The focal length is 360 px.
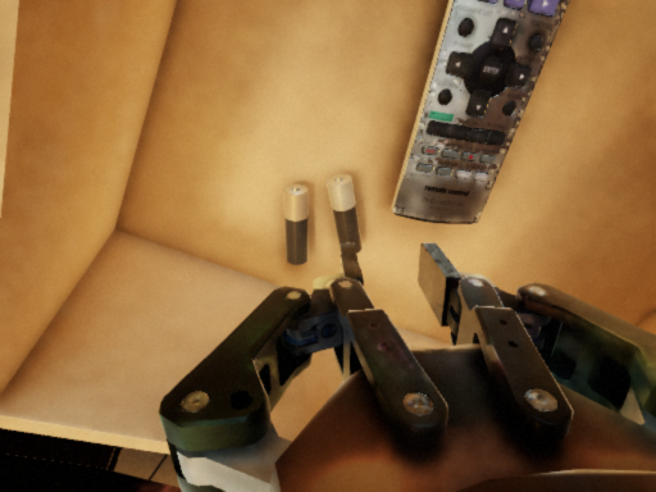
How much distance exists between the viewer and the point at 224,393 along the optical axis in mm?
82

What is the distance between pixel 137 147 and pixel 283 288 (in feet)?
0.404

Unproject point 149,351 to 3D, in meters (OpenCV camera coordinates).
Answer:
(-0.081, 0.048, 0.165)

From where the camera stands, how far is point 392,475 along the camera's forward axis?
0.066 metres

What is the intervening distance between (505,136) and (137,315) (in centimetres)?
19.9

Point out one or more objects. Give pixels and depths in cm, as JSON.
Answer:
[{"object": "grey remote control", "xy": [502, 68], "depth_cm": 16.1}, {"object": "battery", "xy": [297, 197], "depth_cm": 19.7}]

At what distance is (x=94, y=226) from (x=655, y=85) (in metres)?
0.293

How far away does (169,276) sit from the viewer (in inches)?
8.12

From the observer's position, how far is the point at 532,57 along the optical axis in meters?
0.161

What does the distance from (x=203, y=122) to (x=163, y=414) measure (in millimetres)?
147

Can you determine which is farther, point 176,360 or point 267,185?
point 267,185

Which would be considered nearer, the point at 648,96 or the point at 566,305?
the point at 566,305

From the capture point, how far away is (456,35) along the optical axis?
0.154m

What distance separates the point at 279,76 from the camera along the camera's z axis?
17.5cm

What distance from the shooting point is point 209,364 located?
0.300ft

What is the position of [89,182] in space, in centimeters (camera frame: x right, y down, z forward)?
(-8.7, -2.3, 13.2)

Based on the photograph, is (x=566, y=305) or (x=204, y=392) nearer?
(x=204, y=392)

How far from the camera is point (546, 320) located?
0.121 metres
